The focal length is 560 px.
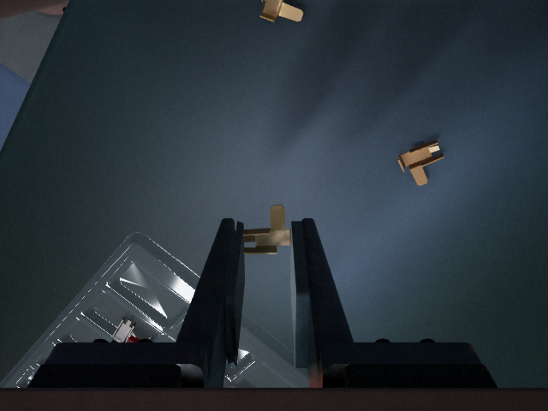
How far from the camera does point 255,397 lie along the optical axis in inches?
3.11

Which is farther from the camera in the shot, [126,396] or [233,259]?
[233,259]

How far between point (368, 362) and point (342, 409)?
17 mm

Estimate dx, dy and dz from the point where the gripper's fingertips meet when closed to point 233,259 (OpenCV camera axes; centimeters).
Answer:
(-0.9, 0.0, -2.6)

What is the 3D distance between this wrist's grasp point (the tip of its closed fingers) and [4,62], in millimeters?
1026

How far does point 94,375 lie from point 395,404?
0.05 metres

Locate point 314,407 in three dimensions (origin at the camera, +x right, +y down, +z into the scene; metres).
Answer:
(0.006, 0.028, 0.077)

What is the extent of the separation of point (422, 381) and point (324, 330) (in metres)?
0.03

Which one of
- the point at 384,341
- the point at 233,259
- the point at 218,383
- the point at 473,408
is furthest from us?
the point at 233,259

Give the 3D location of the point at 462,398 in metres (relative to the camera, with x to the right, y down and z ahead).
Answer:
(0.027, 0.027, 0.079)

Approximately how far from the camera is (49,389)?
8.1 centimetres

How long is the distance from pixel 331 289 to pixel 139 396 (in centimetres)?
5.9

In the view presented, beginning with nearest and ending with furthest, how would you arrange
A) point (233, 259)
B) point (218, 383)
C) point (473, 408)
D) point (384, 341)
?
point (473, 408) → point (384, 341) → point (218, 383) → point (233, 259)

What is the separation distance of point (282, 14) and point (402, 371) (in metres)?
0.14

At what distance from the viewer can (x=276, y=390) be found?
0.08m

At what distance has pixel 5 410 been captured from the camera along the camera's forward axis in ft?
0.25

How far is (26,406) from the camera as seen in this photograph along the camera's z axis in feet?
0.25

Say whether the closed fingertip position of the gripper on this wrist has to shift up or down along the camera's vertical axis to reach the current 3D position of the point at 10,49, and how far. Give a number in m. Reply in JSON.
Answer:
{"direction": "up", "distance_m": 0.298}

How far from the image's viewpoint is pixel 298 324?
131mm

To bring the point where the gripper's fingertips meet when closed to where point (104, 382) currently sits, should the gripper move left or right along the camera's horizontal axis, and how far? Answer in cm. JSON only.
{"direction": "left", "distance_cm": 2.5}

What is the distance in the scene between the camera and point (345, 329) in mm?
114

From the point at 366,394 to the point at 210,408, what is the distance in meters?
0.02

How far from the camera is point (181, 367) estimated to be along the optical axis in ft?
0.30

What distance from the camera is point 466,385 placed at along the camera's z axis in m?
0.09

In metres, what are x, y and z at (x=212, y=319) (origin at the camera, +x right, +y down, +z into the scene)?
(-0.013, 0.024, 0.117)

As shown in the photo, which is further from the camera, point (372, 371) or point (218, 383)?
point (218, 383)

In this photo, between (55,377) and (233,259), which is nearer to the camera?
(55,377)
